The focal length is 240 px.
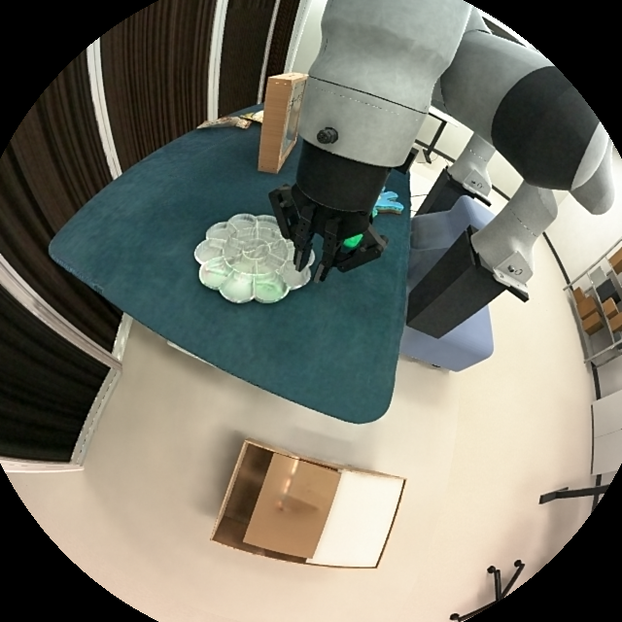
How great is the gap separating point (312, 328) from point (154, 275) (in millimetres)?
240

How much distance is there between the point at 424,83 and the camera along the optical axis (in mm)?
82

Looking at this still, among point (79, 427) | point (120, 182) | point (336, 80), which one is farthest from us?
point (79, 427)

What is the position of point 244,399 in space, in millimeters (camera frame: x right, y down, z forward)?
(-255, 341, 847)

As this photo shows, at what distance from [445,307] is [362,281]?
406 mm

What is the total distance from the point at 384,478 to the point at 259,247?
72.7 centimetres

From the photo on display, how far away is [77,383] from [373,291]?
0.95 m

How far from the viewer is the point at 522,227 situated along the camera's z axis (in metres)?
0.35

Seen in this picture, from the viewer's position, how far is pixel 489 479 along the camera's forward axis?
2.643 ft

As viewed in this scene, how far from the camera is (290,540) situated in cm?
43.9

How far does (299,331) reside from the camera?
29.6cm

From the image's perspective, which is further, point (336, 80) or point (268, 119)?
point (268, 119)

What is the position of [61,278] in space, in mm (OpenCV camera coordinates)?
(-734, -96, 421)

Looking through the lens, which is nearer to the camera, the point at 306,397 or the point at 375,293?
the point at 306,397

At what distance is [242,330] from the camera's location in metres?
0.28

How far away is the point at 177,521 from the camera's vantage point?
21.34 inches

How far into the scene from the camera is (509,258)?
0.40 metres
